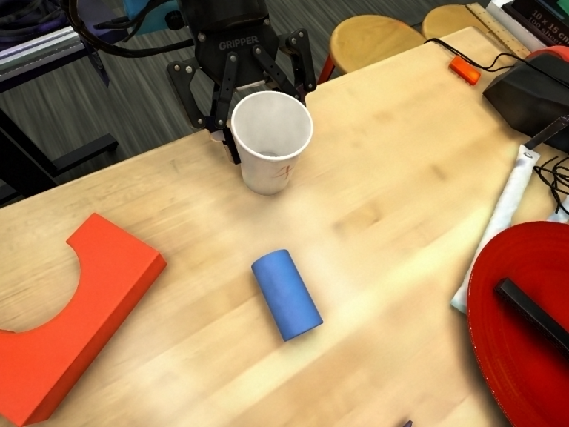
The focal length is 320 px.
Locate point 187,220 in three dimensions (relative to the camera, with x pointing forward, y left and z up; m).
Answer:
(0.344, 0.103, -0.008)

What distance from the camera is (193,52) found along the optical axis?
6.032 ft

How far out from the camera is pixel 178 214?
1.133 ft

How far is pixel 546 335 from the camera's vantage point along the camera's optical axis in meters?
0.320

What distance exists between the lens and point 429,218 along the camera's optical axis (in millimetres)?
383

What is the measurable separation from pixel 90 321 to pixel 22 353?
0.161 ft

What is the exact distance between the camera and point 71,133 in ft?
5.012

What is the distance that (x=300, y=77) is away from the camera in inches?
13.71

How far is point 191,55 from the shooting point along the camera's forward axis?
182.7 cm

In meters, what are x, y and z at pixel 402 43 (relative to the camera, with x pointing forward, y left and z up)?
(1.032, -0.379, 0.546)

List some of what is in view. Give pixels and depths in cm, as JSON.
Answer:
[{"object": "blue cylinder block", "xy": [277, 285], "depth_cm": 28.9}, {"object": "white cup", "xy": [255, 130], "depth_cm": 35.3}, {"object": "red arch block", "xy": [84, 328], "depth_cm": 25.5}]

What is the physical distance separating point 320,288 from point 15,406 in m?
0.256

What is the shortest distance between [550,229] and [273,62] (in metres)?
0.364

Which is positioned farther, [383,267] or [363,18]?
[363,18]

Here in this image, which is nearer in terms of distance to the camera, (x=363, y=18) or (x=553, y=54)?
(x=553, y=54)

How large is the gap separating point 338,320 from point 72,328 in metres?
0.230

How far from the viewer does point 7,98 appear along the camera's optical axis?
1.568 meters

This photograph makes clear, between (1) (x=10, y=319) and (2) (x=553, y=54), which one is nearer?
(1) (x=10, y=319)
